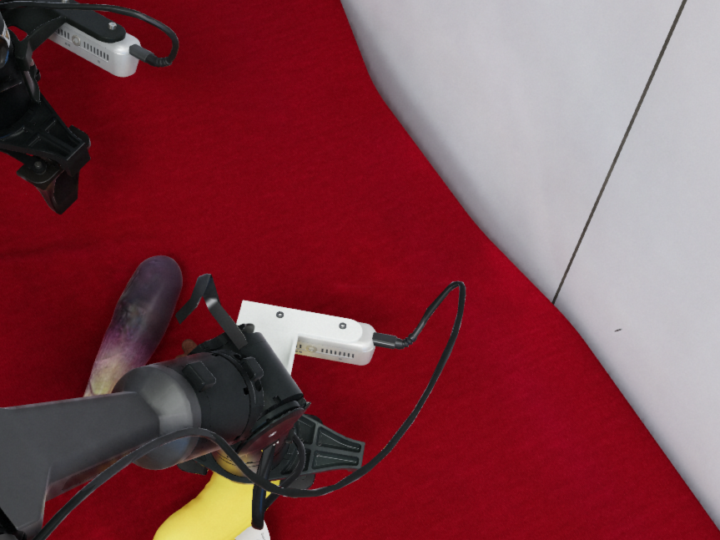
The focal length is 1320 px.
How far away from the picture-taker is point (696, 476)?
3.623 feet

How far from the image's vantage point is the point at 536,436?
3.681 feet

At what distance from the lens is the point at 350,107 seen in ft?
4.190

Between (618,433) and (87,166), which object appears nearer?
(618,433)

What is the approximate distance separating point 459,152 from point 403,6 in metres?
0.147

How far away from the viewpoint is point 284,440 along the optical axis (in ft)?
2.908

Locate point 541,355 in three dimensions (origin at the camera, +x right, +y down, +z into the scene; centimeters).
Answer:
(16.0, 7.5, 116.1)

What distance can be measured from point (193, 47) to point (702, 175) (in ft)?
1.886

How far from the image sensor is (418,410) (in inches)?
34.12

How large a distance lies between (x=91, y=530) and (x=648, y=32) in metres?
0.572

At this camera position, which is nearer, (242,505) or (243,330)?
(243,330)

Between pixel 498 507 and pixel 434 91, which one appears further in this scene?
pixel 434 91

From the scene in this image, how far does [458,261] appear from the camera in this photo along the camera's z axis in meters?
1.202

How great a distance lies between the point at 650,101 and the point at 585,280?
0.241 m

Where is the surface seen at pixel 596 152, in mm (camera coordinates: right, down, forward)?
(186, -92, 1030)

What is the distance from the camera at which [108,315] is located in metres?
1.145

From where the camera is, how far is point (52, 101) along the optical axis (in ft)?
4.101
